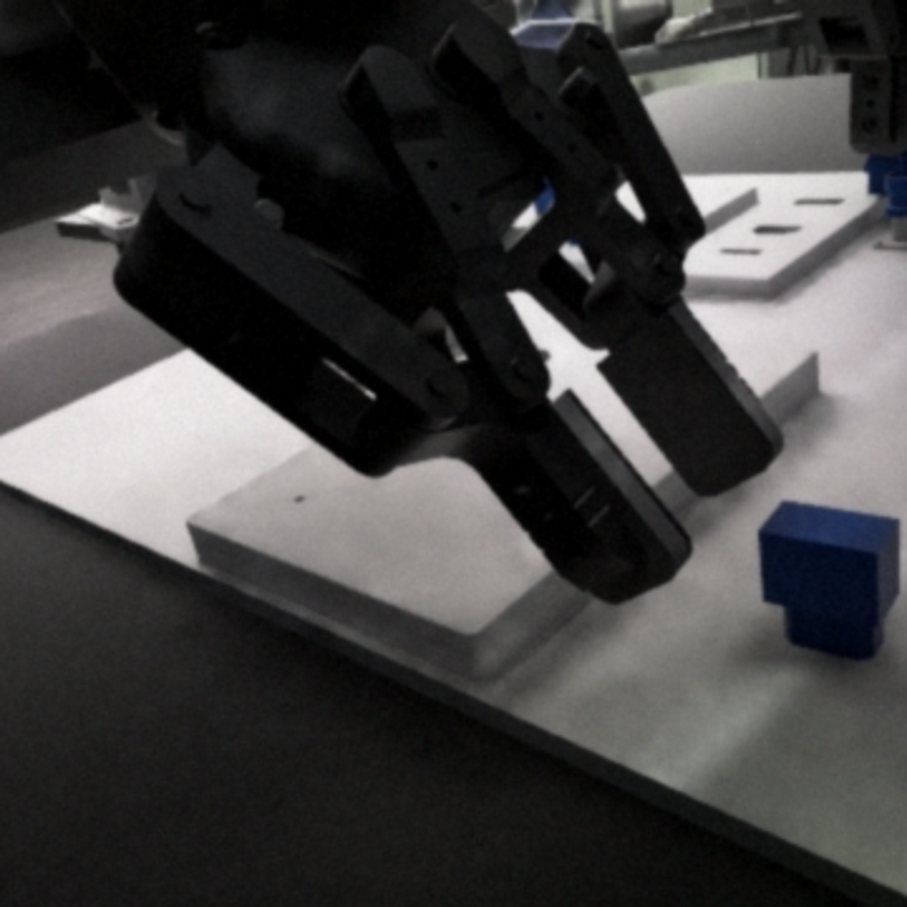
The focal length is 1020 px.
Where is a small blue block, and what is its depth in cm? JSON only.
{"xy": [832, 560], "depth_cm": 18.1}
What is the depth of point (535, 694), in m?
0.201
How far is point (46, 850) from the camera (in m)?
0.200
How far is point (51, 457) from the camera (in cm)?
37.4
